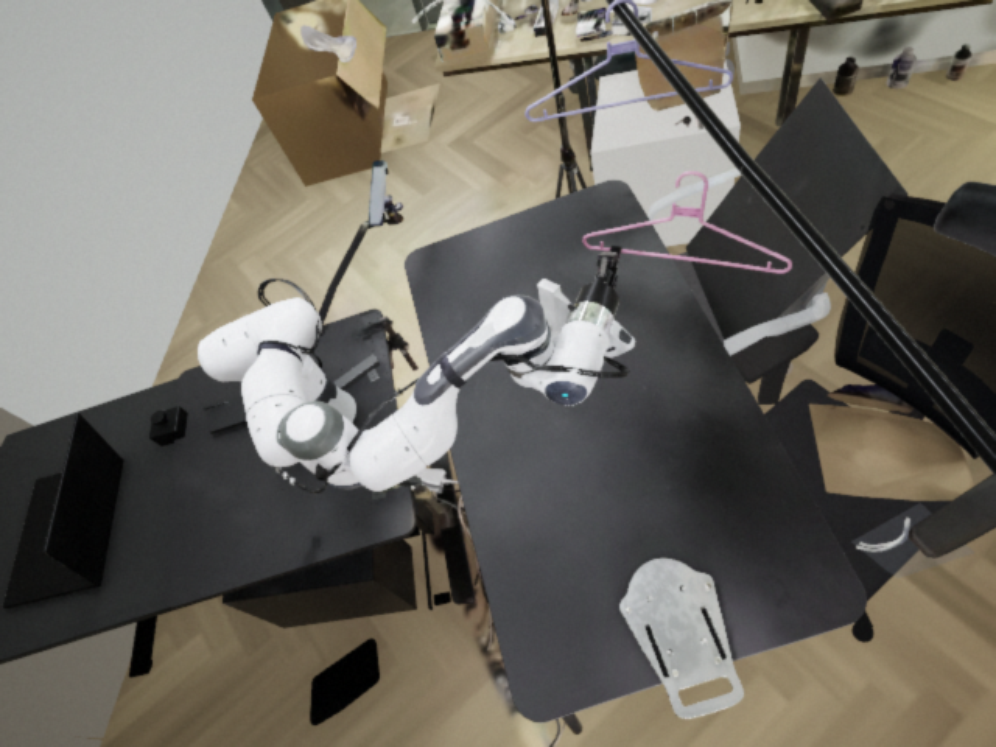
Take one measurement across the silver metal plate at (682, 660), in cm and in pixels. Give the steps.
Physical size ≈ 16.0 cm
Edges: (641, 648), (723, 625)
Apparent size = √((723 - 641)² + (648 - 625)²) = 85 px
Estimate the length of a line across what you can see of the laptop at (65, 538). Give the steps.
Physical size ≈ 40.6 cm
Edges: (50, 599), (94, 429)
Apparent size = √((94 - 50)² + (599 - 429)²) = 176 px
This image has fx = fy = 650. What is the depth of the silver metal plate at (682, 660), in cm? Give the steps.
Depth = focal length · physical size / apparent size = 650 · 16.0 / 85 = 122.4 cm
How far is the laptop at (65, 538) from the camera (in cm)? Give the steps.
Depth = focal length · physical size / apparent size = 650 · 40.6 / 176 = 149.9 cm
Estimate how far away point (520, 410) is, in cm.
159.3
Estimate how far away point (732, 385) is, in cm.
150.6
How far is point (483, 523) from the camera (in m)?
1.46
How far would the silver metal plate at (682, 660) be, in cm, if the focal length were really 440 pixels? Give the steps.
Depth = focal length · physical size / apparent size = 440 · 16.0 / 85 = 82.8 cm
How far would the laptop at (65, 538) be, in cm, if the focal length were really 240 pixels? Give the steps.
Depth = focal length · physical size / apparent size = 240 · 40.6 / 176 = 55.4 cm
